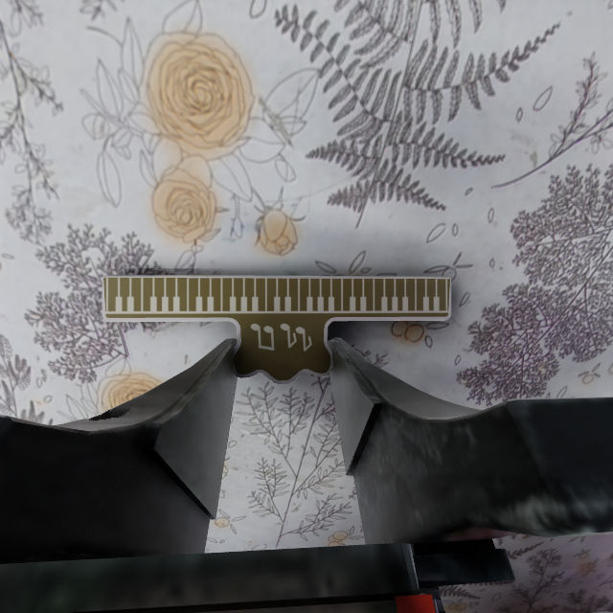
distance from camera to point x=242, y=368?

13.5 centimeters.

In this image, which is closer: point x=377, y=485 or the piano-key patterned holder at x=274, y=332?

Point x=377, y=485.

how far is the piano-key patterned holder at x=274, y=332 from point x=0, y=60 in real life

14.0 centimeters.

